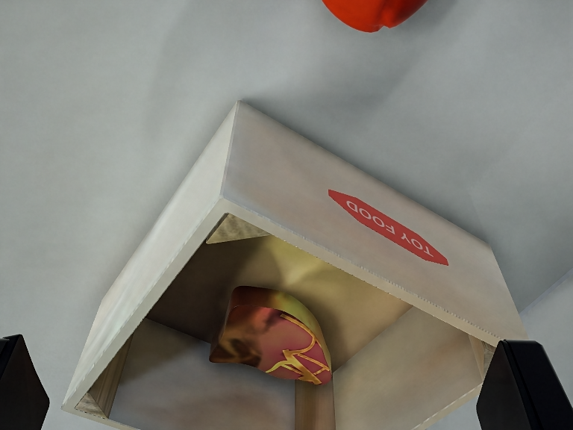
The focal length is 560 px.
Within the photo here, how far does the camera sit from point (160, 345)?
274mm

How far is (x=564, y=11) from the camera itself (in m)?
0.188

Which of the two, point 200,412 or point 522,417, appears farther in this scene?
point 200,412

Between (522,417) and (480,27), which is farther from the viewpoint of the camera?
(480,27)

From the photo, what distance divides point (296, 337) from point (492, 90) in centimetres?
14.0

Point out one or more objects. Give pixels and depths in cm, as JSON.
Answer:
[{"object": "toy food", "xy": [283, 337], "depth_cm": 26.9}]

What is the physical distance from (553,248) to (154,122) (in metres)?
0.184

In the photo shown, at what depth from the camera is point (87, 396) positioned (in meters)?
0.223

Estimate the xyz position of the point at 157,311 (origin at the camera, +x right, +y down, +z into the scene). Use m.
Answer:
(-0.063, 0.048, 0.277)

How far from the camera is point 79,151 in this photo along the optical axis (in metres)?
0.224

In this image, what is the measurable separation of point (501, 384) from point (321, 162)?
12.9 centimetres

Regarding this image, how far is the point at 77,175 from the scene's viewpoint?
0.231 meters

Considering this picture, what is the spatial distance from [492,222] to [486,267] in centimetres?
2.4

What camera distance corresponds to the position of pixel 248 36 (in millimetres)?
194

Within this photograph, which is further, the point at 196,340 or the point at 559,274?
the point at 196,340

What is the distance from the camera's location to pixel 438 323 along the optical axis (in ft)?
0.825

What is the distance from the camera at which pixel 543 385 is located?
87mm

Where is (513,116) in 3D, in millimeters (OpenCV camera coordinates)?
(86, -37, 213)
